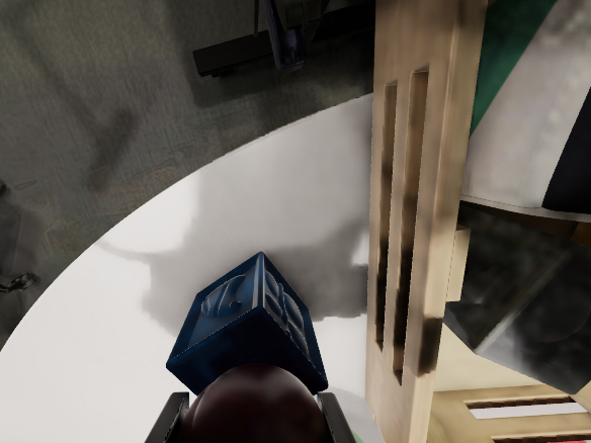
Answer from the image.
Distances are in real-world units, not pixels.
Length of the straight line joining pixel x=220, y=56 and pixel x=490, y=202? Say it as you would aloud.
seven hundred fifty-nine millimetres
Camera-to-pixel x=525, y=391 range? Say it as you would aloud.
one hundred ninety-nine millimetres
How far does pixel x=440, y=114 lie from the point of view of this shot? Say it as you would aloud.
eighty-three millimetres
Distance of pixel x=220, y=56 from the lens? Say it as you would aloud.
six hundred ten millimetres
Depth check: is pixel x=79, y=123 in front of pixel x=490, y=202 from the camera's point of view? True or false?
false
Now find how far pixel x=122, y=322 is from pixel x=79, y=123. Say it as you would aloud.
nine hundred forty-three millimetres
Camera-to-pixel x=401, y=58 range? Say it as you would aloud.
ninety-nine millimetres
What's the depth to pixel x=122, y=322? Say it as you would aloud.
one hundred forty-seven millimetres
